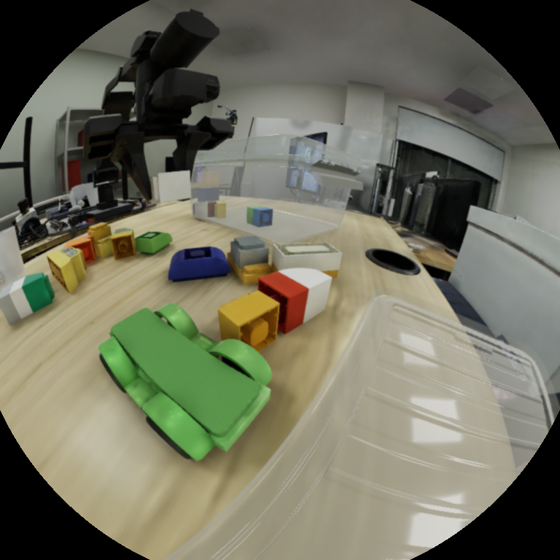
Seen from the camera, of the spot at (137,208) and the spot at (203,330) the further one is the spot at (137,208).
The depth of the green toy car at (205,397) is seven centimetres.
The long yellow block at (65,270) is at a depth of fourteen centimetres.
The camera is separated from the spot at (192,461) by six centimetres.
